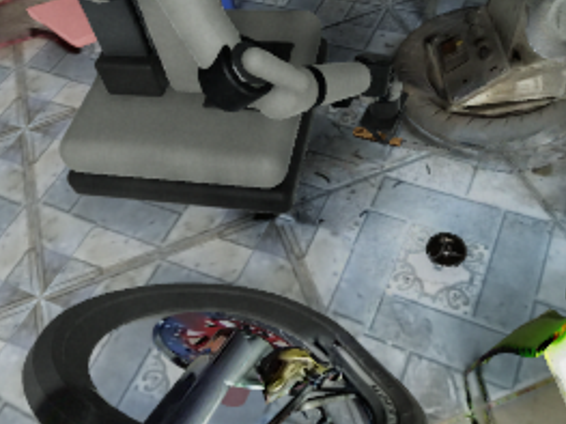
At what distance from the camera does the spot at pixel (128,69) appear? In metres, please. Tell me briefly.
Around 1.181 m.
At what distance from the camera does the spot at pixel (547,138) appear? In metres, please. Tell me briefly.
Around 1.207 m.
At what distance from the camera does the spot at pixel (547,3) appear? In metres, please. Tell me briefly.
Around 0.926 m.
